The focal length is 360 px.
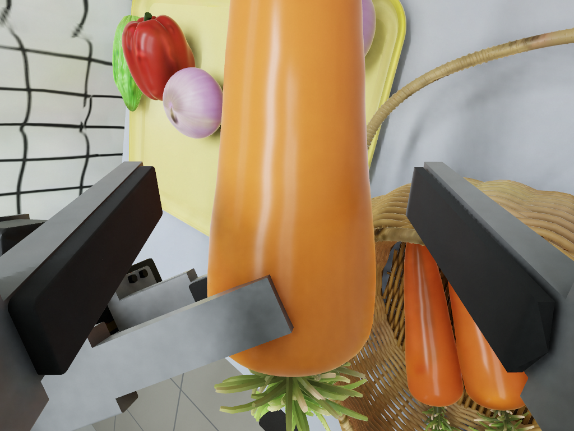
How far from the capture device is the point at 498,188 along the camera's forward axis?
19.5 centimetres

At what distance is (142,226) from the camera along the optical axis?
7.3 cm

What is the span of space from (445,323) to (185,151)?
1.312 feet

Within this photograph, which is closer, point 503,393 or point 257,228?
point 257,228

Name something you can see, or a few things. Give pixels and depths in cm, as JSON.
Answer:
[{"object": "orange carrot", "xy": [308, 218], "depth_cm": 8.0}, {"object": "purple onion", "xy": [186, 98], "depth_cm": 40.8}, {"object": "red bell pepper", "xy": [160, 58], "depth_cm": 42.8}]

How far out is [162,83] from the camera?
0.446 m

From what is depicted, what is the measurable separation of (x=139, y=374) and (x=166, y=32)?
17.18 inches

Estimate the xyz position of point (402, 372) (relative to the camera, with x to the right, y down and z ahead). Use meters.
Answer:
(0.107, 0.147, 0.338)

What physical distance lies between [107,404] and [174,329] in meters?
0.026

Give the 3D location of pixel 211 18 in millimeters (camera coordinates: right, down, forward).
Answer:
(-94, -245, 452)

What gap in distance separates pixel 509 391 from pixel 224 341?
261 millimetres

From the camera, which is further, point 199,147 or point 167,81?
point 199,147

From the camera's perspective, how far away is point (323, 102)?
7.9 centimetres

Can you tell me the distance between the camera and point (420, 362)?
0.965 ft

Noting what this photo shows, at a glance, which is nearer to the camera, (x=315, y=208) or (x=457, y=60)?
(x=315, y=208)

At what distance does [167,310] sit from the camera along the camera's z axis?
141 millimetres

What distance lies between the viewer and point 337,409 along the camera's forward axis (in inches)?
4.36

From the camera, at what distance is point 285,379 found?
0.366ft
